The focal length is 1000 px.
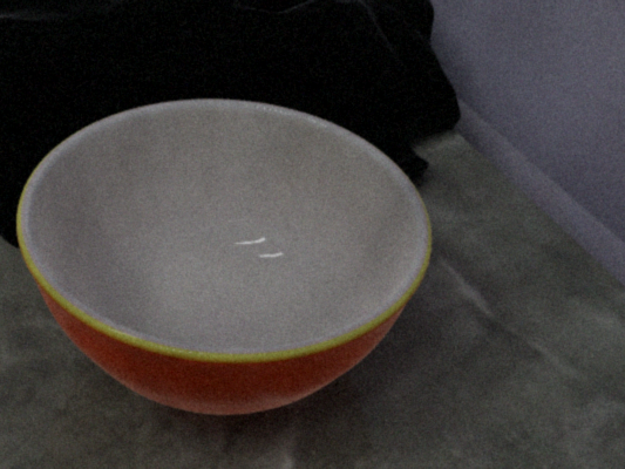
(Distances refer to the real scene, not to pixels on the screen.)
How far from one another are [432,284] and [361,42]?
12.0 centimetres

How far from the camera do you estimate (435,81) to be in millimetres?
448

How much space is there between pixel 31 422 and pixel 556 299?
185mm

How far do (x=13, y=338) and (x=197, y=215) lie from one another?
0.234 feet

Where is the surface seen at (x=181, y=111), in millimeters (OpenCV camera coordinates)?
(-43, -40, 326)

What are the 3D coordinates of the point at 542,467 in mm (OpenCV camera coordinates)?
(69, 70, 300)

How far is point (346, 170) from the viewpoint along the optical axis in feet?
1.064

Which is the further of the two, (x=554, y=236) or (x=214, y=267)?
(x=554, y=236)

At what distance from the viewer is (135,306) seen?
1.036ft

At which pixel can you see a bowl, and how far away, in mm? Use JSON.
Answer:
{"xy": [250, 244], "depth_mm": 339}

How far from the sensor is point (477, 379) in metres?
0.325

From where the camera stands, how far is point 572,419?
0.316m

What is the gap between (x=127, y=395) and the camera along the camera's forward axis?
0.998ft

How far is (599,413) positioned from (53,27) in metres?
0.241

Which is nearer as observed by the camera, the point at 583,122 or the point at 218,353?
the point at 218,353

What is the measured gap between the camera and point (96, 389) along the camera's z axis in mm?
305

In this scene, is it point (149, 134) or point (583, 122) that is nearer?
point (149, 134)

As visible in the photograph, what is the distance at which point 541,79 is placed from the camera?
47.2 cm
